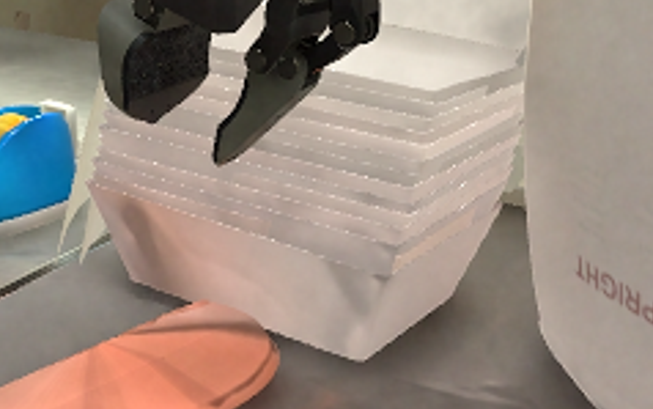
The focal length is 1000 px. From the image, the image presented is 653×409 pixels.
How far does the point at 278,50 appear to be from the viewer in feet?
1.114

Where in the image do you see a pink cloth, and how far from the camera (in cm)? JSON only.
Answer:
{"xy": [64, 399], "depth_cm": 39.9}

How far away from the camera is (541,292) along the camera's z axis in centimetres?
47.6

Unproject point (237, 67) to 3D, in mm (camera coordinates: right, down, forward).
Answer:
(-42, -65, 478)

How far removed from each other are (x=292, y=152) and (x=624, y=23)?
0.539 ft

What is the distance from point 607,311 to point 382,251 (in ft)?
0.332

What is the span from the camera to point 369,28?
0.346 m

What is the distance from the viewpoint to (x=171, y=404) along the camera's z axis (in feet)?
1.324

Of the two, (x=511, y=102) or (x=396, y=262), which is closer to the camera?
(x=396, y=262)

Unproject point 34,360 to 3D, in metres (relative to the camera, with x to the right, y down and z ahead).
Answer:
(-0.133, 0.071, 0.455)

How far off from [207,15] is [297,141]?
22.3cm

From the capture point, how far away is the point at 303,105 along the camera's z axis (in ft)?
1.516

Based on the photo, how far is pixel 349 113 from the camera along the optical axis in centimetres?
45.0

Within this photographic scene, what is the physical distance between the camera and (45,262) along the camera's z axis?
0.564 meters

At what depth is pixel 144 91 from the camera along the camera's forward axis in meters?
0.363

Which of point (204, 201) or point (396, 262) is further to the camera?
point (204, 201)

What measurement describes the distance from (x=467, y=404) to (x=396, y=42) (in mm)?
231
